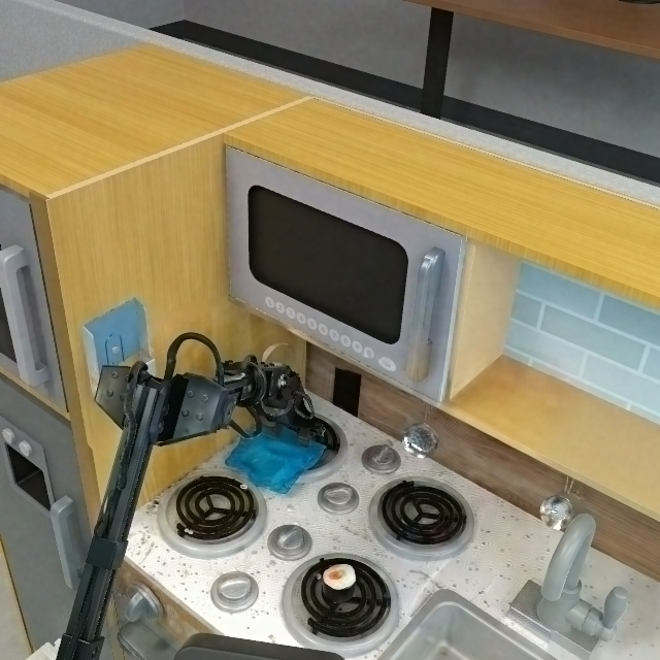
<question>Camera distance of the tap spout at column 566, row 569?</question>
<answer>78.5 centimeters</answer>
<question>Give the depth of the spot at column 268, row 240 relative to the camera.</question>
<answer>93.8 centimeters</answer>
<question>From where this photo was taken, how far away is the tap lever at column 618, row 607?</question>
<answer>84.7 centimeters</answer>
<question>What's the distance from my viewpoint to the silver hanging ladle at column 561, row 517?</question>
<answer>98.2 centimeters</answer>
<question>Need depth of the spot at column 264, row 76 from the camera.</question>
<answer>115.2 centimeters</answer>
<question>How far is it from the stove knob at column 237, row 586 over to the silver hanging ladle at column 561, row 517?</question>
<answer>38.8 centimeters</answer>
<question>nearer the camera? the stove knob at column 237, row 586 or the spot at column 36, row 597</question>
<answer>the stove knob at column 237, row 586</answer>
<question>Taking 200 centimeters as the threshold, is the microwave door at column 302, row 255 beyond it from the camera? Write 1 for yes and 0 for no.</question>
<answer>0</answer>
